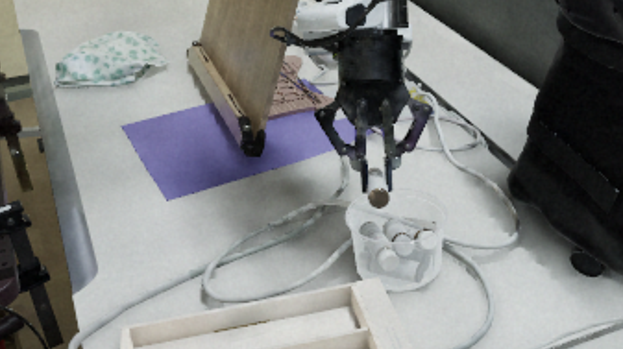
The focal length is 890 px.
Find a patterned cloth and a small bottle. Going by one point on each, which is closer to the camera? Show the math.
Patterned cloth: pixel (124, 48), depth ≈ 162.9 cm
Small bottle: pixel (379, 198), depth ≈ 98.3 cm
Comparison: 98.3 < 162.9
Answer: small bottle
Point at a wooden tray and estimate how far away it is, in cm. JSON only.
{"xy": [346, 325], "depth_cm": 96.0}
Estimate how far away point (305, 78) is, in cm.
155.6
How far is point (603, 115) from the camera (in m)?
1.029
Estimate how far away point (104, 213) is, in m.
1.195
